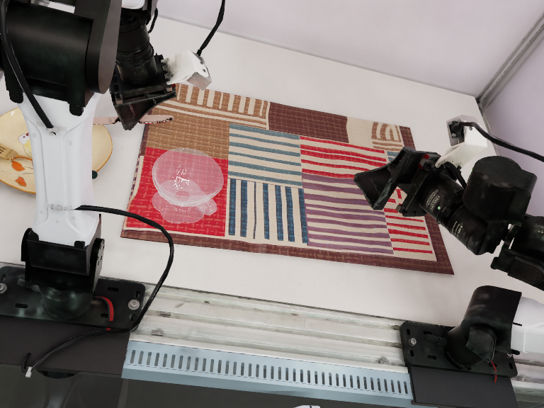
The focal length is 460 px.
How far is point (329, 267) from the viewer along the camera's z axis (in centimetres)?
81.1

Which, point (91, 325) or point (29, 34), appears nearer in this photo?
point (29, 34)

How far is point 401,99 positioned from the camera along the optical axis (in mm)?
1177

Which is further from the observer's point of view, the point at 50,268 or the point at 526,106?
the point at 526,106

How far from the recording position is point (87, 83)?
15.62 inches

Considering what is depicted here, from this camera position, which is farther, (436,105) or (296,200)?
(436,105)

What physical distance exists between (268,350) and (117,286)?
240mm

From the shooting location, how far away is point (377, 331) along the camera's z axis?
758 millimetres

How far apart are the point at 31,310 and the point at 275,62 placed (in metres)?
0.778

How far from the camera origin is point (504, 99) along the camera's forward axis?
4.140 ft

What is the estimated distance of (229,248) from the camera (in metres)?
0.777

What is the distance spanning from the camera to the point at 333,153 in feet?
3.233

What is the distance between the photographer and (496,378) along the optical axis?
753 millimetres

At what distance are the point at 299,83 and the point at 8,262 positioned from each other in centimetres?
72.7

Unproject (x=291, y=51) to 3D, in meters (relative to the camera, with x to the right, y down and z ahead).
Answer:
(0.049, -0.388, 1.176)

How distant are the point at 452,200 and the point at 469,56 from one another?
78.7 centimetres

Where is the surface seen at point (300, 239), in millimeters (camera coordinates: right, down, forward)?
(51, 64, 826)

